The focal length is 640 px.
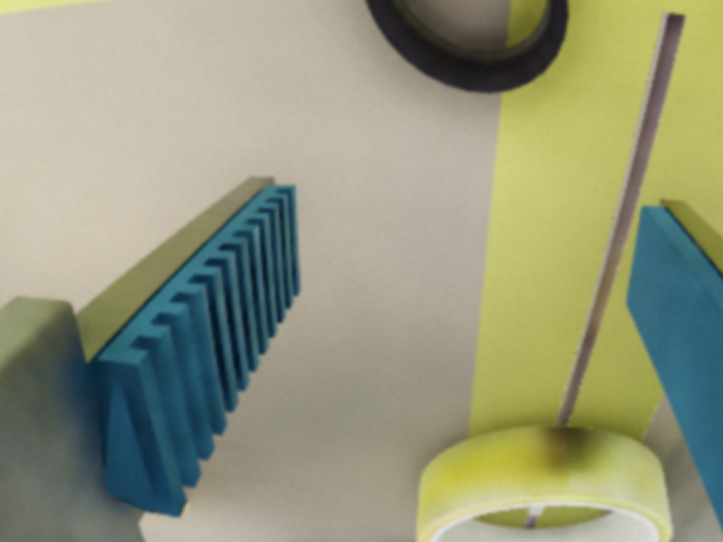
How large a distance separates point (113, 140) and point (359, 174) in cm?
5.6

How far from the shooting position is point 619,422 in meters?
0.176

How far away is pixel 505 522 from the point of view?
23.3 centimetres

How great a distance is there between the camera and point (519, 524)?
23.3 cm

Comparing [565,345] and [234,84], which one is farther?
[565,345]

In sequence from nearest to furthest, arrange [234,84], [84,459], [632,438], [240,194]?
[84,459] < [240,194] < [234,84] < [632,438]

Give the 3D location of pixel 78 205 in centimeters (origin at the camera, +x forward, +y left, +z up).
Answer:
(14.8, 7.1, 1.6)

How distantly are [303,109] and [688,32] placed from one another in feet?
0.240

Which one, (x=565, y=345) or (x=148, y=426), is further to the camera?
(x=565, y=345)

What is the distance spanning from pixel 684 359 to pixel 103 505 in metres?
0.057

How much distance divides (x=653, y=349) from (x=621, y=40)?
0.190 feet

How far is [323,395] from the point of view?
18.6 centimetres

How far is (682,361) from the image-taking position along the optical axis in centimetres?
6.1

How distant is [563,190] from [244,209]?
0.236 ft

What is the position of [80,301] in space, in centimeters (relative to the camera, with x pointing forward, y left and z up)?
(17.4, 8.3, -0.8)

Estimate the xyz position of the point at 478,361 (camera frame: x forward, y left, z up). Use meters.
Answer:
(0.165, -0.031, -0.024)

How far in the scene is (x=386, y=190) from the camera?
13.1 cm

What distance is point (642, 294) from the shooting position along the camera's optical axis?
0.078m

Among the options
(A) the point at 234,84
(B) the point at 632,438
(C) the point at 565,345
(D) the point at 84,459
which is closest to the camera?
(D) the point at 84,459

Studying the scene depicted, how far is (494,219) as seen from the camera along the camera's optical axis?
13.1cm

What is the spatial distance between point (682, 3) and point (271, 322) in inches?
3.30

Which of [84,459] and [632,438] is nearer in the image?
[84,459]

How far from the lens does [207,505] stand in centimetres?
26.1
